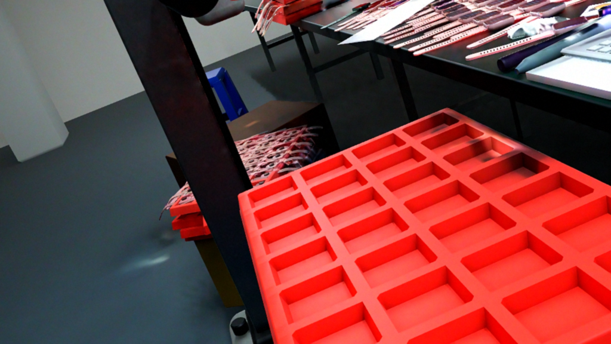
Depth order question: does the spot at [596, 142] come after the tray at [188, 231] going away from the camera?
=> yep
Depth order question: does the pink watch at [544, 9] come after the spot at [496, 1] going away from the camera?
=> nope
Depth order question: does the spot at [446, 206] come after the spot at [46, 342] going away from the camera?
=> nope
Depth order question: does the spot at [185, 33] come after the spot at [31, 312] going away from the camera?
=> nope
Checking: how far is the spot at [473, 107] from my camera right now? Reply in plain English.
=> Seen from the camera, the spot at [473, 107] lies at a depth of 230cm.
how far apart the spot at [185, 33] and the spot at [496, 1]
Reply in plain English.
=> The estimated distance from the spot at [496, 1] to the spot at [185, 33] is 56cm.
